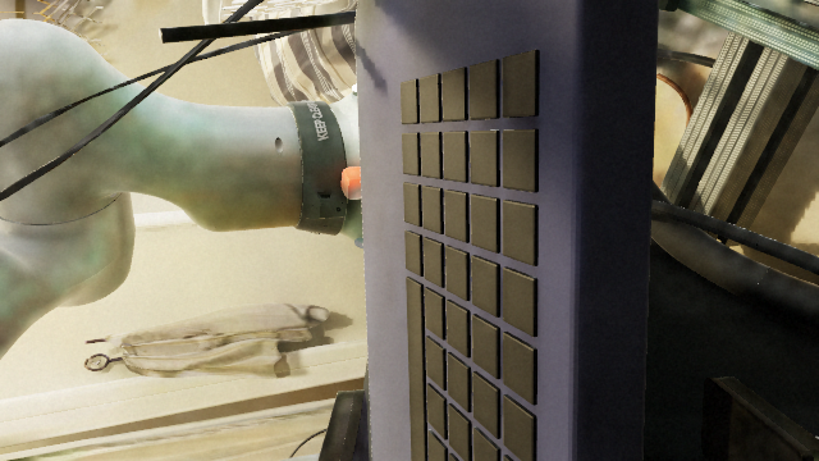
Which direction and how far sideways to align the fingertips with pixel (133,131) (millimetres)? 233 mm left
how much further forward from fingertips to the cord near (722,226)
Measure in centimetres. roughly 11.6 cm
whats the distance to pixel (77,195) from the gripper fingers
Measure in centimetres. roughly 40.5 cm
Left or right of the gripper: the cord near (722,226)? right
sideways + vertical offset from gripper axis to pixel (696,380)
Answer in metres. 0.082 m right, 0.025 m down
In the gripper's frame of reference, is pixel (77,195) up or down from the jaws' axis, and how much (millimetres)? 22 mm up
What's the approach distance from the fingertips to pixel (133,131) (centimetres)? roughly 30.0 cm
